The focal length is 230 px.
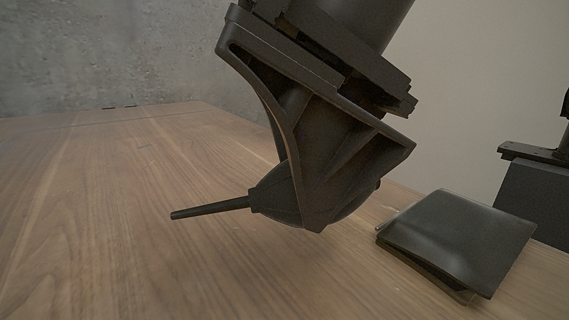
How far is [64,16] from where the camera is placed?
2.216 ft

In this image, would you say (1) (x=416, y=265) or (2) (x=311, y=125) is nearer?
(2) (x=311, y=125)

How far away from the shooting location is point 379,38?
0.360 ft

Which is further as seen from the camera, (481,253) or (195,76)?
(195,76)

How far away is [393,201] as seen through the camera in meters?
0.279

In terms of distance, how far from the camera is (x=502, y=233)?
205mm

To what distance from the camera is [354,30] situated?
10.3 cm

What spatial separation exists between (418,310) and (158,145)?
47.2 cm

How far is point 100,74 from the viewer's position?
762 mm

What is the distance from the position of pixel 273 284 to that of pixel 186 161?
0.900 ft

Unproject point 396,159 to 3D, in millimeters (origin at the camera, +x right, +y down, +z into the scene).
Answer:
(56, 0, 117)

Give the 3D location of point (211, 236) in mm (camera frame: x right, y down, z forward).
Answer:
(-69, 73, 221)

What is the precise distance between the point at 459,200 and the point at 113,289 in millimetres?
318

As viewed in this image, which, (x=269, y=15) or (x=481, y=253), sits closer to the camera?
(x=269, y=15)

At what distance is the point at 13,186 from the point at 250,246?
342 millimetres

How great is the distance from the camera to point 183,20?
846 millimetres

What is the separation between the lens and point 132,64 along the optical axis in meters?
0.802
